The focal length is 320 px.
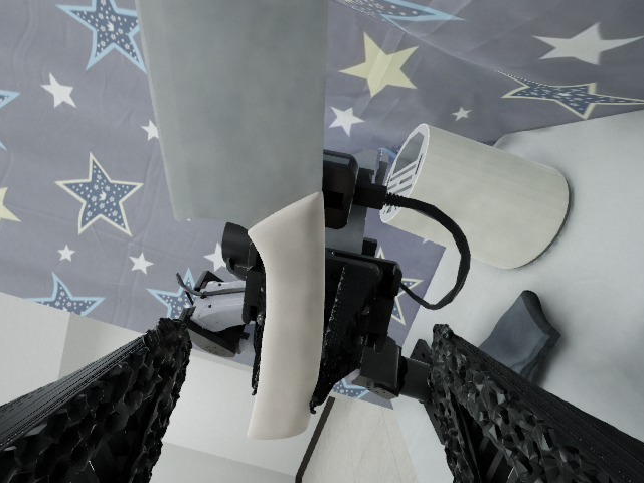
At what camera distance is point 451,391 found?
86mm

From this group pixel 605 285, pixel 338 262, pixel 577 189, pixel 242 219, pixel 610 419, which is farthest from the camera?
pixel 577 189

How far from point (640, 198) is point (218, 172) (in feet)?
1.39

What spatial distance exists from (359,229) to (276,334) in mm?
115

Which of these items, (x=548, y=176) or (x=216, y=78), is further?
(x=548, y=176)

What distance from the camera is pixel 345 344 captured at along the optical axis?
0.19 m

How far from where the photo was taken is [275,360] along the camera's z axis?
0.12m

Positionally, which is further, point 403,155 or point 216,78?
point 403,155

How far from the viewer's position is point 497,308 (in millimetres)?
476

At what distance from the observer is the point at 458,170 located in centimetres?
39.2

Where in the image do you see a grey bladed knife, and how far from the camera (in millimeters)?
(213, 69), 86 millimeters

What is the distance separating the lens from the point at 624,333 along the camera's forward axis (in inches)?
11.86

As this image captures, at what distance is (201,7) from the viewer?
0.08 meters

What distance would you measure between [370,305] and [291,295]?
0.310 feet

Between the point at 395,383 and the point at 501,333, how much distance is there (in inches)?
7.12

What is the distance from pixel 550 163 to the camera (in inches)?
18.45

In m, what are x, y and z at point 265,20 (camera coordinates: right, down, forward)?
(-0.014, -0.055, 0.081)

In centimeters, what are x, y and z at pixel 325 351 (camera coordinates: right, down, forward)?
(0.1, 4.8, 13.9)
